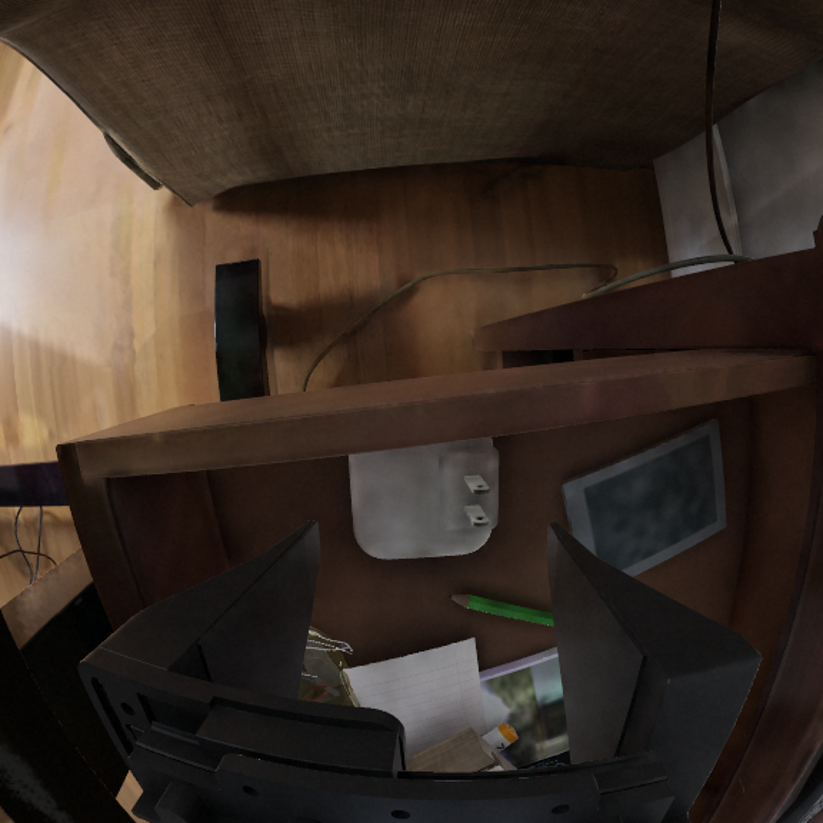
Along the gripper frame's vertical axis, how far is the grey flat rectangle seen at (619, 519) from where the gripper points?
25 millimeters down
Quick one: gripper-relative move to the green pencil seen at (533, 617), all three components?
48 millimeters to the right, 75 millimeters down and 67 millimeters forward
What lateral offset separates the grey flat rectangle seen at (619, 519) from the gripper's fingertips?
92 millimeters to the right
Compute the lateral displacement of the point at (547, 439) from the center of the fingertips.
51 millimeters to the right
